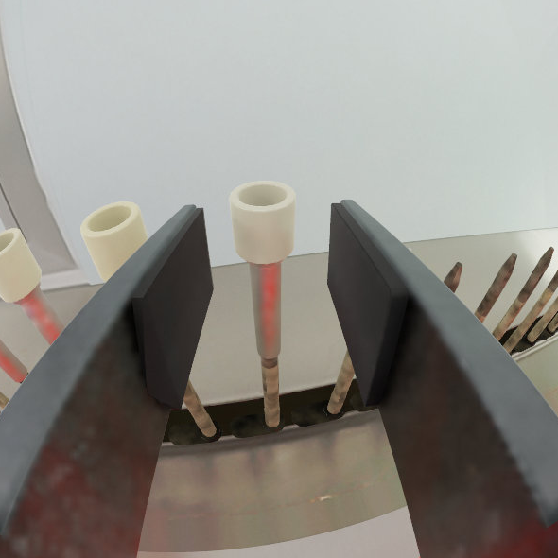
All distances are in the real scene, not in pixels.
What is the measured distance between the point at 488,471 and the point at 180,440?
0.242 meters

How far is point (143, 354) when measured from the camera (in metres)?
0.046

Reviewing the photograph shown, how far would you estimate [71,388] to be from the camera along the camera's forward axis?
0.089 ft

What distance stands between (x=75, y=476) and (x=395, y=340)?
5.0 cm

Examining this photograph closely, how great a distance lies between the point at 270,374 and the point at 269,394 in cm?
2.6

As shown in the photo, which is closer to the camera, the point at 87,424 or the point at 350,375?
the point at 87,424

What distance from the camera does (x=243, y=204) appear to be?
9.0cm

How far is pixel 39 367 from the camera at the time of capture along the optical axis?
2.8cm

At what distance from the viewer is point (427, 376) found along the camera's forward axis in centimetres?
3.7

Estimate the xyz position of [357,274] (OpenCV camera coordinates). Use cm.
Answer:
(1.7, -0.1, 6.4)

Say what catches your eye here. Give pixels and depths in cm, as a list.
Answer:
- silver tube [261,235]: 9.4 cm
- pin rack [525,342]: 27.0 cm

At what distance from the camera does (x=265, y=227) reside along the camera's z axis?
0.092 m

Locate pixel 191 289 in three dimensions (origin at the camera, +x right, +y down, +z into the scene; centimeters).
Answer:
(-2.1, 0.3, 7.3)

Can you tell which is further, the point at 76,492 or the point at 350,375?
the point at 350,375

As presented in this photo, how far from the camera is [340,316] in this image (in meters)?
0.081

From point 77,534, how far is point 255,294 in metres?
0.104

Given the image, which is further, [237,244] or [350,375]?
[350,375]

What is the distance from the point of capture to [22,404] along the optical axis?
23 mm
